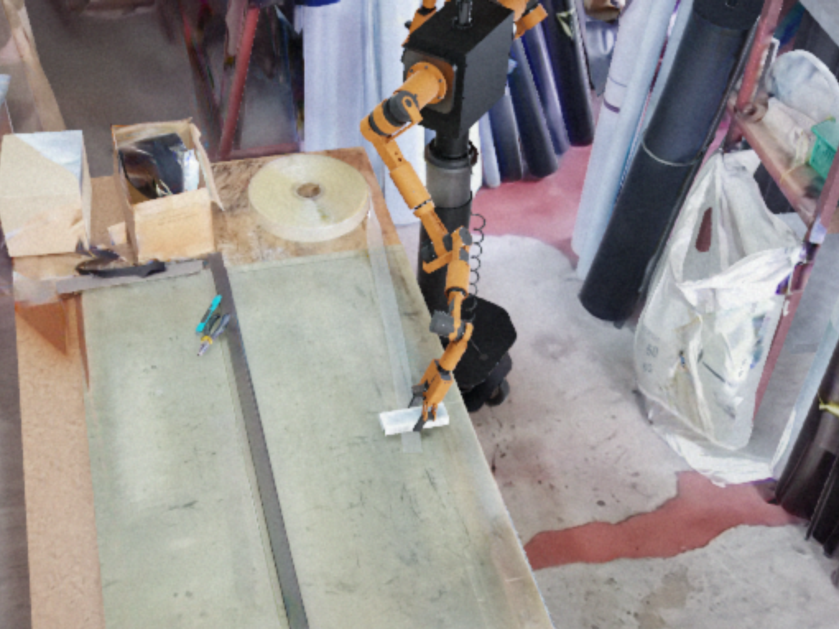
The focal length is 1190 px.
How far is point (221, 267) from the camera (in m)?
3.661
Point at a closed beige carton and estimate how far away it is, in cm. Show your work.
Pixel: (50, 188)
Opposite edges: (40, 133), (47, 253)
Apparent size = √((47 − 40)² + (253 − 133)²) = 120 px
True size ≈ 39.2 cm
Depth = focal length × true size / apparent size = 1190 × 39.2 / 120 = 388.7 cm
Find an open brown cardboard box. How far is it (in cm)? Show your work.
Pixel: (176, 167)
Opposite edges: (120, 200), (212, 174)
Apparent size = √((212 − 120)² + (200 − 174)²) = 96 px
True size ≈ 31.7 cm
Depth = focal length × true size / apparent size = 1190 × 31.7 / 96 = 392.9 cm
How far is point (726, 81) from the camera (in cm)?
385.1
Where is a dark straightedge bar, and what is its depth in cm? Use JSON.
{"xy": [219, 270], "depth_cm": 365.0}
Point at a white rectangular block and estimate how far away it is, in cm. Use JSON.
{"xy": [398, 425], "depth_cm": 316.6}
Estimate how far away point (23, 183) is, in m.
3.624
